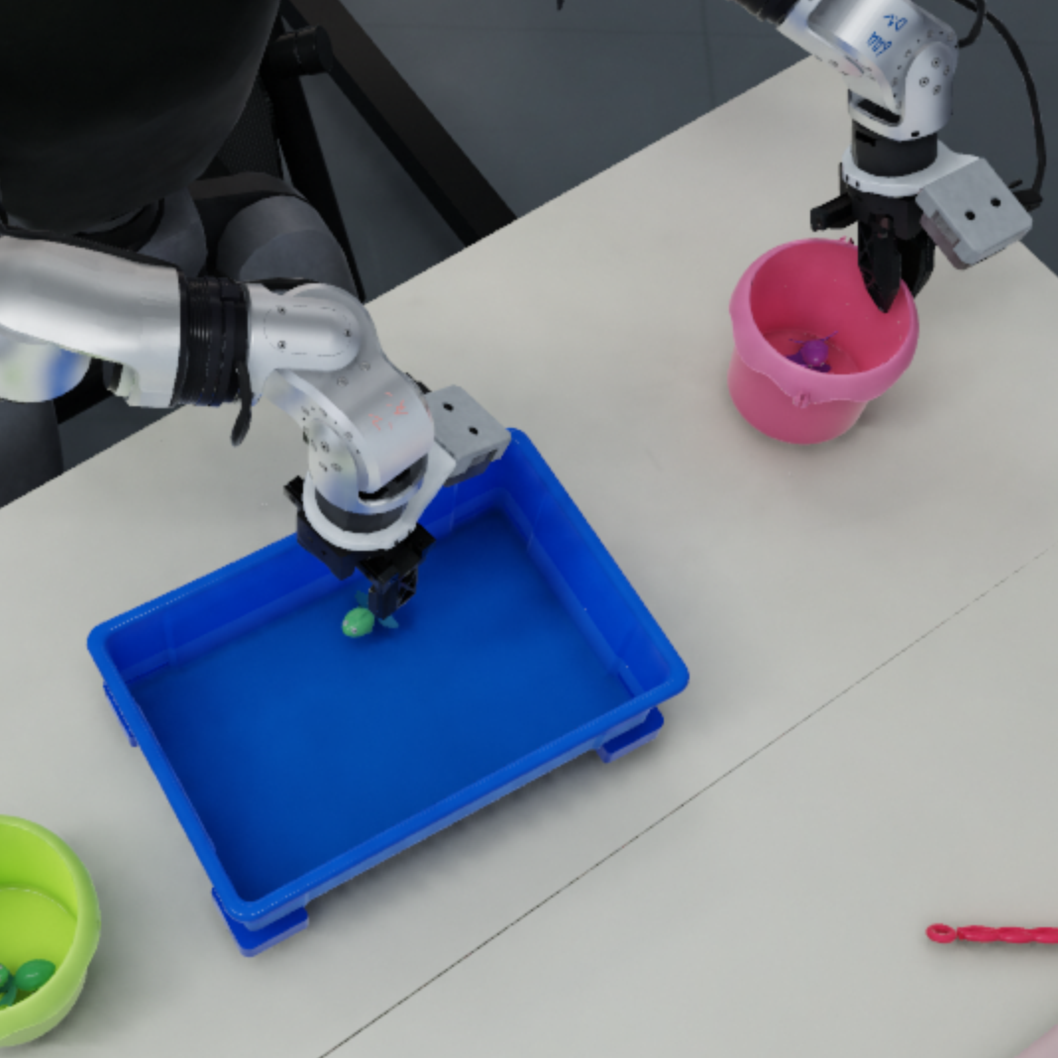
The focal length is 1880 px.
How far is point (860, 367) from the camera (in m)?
1.268
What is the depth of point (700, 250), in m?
1.324
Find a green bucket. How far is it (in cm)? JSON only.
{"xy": [40, 900], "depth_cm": 108.2}
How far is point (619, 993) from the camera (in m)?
1.063
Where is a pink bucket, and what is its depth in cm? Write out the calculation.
Pixel: (795, 300)
Edges: (743, 271), (874, 397)
Size in the image = √((874 - 743)² + (397 - 271)²) = 182 px
Actual size ≈ 11.4 cm
Distance from the camera = focal length · actual size / size in the image = 1880 · 11.4 / 182 = 117.8 cm
